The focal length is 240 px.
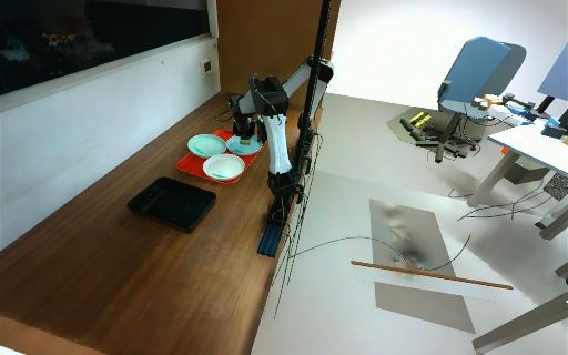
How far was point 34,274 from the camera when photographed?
0.67 m

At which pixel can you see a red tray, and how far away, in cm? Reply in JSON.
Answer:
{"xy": [184, 165], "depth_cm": 109.3}

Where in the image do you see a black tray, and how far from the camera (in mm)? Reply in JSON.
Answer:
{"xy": [192, 206], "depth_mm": 897}

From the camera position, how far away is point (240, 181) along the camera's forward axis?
41.17 inches

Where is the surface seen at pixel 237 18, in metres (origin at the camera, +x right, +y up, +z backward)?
(-0.294, 1.017, -1.516)

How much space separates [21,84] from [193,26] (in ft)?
3.20

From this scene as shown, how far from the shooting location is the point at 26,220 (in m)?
0.76

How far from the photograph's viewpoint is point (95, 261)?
71.6 cm

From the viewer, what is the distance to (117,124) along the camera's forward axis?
39.88 inches

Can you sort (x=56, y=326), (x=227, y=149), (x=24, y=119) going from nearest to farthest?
(x=56, y=326)
(x=24, y=119)
(x=227, y=149)

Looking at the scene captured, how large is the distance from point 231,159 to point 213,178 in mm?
169

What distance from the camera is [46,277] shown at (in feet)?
2.19

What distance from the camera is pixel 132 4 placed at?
1.00 metres

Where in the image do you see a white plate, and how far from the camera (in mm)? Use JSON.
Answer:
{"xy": [215, 169], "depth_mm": 1087}

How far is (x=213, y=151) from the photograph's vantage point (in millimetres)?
1187

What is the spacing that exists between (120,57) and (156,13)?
1.043 feet

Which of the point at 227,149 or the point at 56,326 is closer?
the point at 56,326

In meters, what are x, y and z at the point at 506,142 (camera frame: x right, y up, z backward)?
(1.445, 0.227, -1.542)

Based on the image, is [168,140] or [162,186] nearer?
[162,186]

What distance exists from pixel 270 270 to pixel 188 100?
46.64 inches
